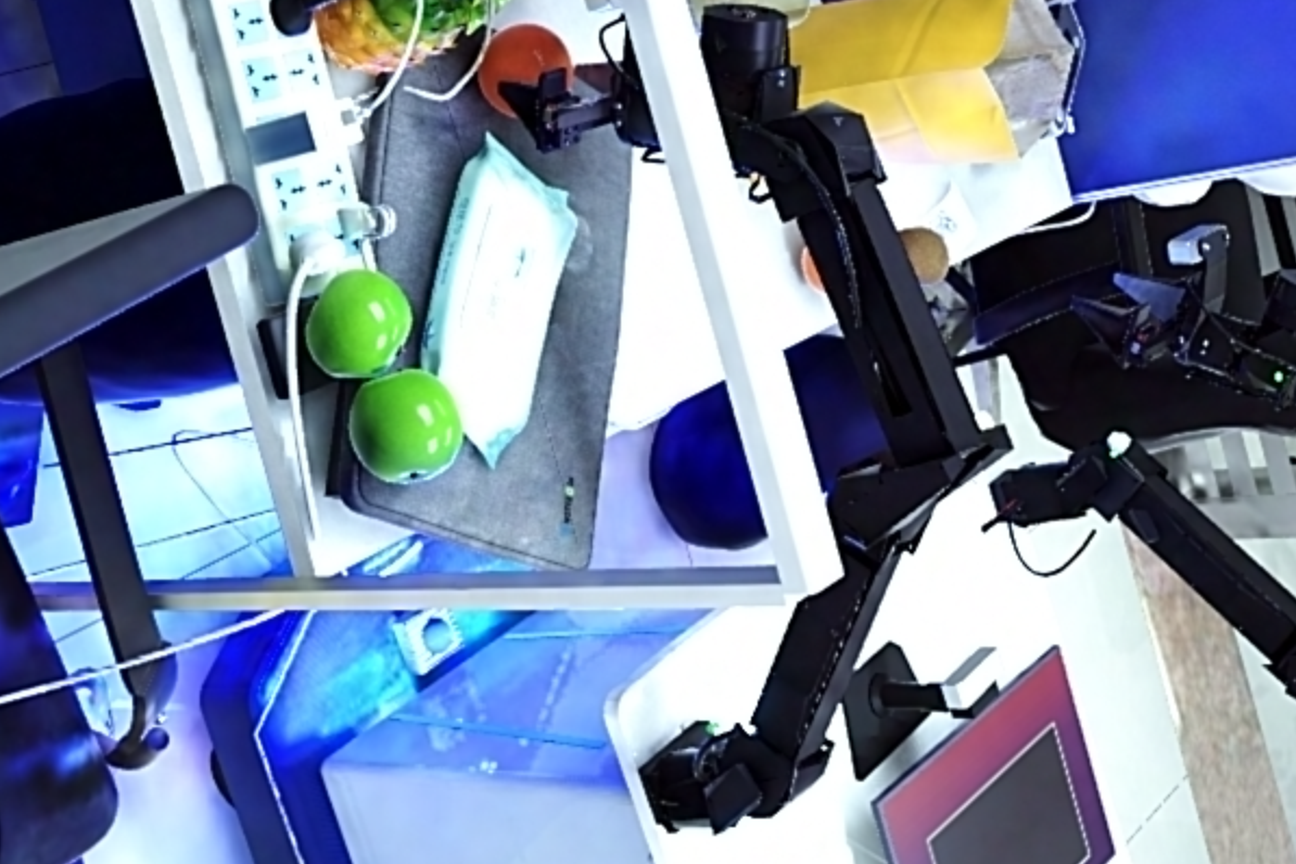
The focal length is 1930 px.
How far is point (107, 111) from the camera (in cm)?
170.6
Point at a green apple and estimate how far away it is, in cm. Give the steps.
Position in the image: (417, 430)
Opposite edges: (350, 425), (462, 425)
Apparent size = 462 - 350 = 112 px
True size ≈ 7.8 cm
Depth = focal length * true size / apparent size = 1930 * 7.8 / 112 = 134.4 cm
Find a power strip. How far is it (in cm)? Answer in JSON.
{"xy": [274, 74], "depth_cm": 138.8}
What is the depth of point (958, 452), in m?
1.305
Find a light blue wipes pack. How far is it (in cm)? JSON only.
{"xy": [515, 263], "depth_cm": 147.6}
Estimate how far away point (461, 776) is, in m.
1.922
